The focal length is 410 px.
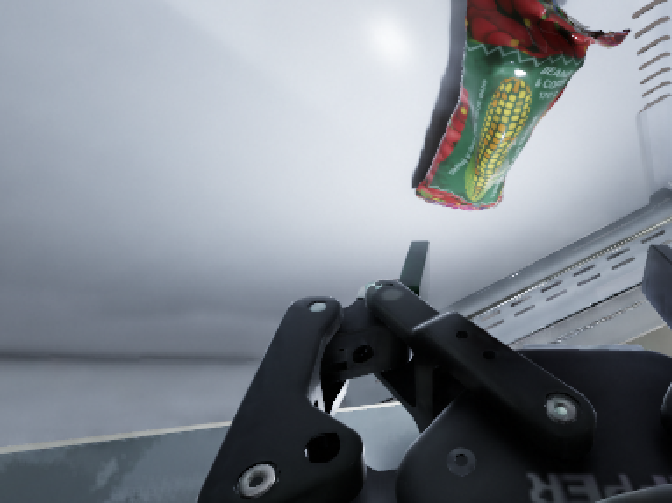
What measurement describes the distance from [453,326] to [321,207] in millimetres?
214

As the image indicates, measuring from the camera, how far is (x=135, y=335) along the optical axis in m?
0.43

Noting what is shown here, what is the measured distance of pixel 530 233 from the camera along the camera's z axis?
0.39 m

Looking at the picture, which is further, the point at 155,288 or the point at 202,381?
the point at 202,381

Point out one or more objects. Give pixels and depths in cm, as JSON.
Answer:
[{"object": "red green food packet", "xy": [518, 28], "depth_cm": 14.3}]

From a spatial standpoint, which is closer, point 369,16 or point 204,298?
point 369,16

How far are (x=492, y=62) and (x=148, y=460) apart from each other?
18.2 centimetres

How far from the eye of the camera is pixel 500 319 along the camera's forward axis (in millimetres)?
491

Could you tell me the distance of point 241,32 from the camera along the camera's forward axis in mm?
181

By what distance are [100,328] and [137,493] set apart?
0.924ft

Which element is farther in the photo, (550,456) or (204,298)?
(204,298)

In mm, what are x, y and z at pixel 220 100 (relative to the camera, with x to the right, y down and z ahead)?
(-45, -72, 211)

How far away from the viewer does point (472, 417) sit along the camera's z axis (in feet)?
0.25

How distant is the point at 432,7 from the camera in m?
0.17

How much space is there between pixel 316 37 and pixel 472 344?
15.5cm

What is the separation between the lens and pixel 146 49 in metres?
0.19

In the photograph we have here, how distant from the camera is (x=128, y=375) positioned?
1.517 ft

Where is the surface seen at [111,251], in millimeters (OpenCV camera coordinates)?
(-121, -4, 311)
